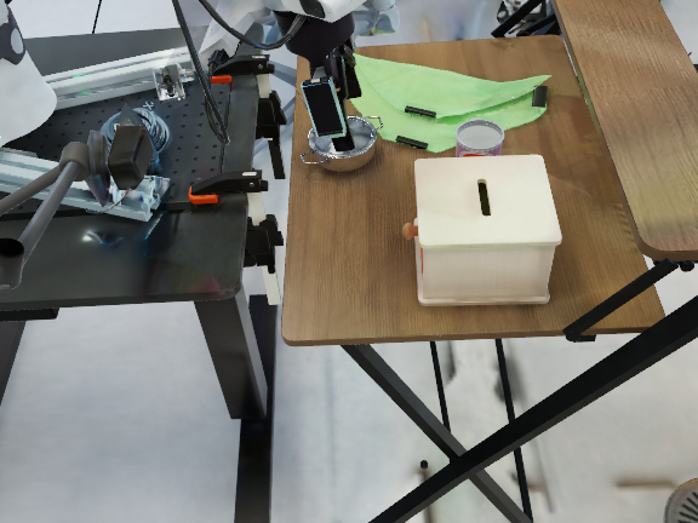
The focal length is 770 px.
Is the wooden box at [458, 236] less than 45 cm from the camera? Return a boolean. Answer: False
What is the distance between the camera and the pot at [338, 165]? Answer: Approx. 110.0 cm.
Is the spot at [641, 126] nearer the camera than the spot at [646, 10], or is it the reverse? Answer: The spot at [641, 126].
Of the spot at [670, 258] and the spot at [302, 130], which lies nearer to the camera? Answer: The spot at [670, 258].
